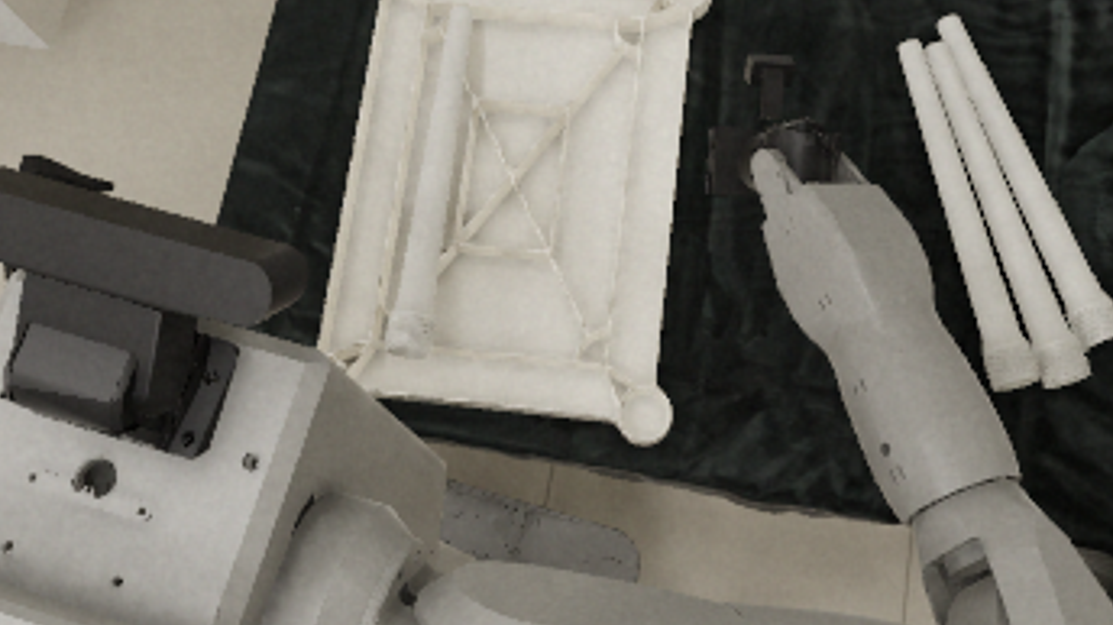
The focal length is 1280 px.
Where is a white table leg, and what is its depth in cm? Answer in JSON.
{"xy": [994, 195], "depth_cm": 143.4}
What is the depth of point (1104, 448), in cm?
137.6
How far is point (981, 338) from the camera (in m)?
1.42
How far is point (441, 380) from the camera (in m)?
1.44
